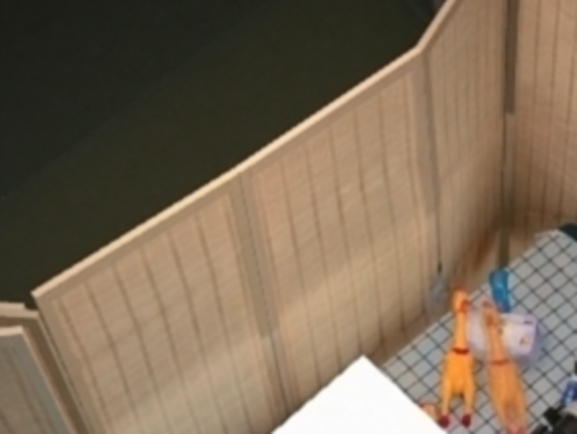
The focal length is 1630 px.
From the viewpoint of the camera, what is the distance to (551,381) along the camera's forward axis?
392.9cm

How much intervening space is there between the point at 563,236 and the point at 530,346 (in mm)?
378

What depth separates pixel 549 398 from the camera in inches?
153.78

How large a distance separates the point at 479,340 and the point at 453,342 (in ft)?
0.372

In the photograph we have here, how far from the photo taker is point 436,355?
3.999 metres

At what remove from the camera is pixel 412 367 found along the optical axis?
398.8 centimetres

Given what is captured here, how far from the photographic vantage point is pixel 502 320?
3936 mm

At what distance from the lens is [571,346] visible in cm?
397.3

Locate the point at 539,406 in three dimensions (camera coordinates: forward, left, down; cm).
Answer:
(389.7, -60.4, 45.7)

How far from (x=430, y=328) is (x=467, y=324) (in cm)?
13.0

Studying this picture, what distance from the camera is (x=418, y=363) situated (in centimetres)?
399.2

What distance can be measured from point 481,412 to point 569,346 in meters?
0.281

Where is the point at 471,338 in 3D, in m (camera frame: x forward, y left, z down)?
(3.918, -0.442, 0.294)

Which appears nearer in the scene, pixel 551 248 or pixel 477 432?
pixel 477 432

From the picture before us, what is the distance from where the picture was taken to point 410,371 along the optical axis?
3982mm
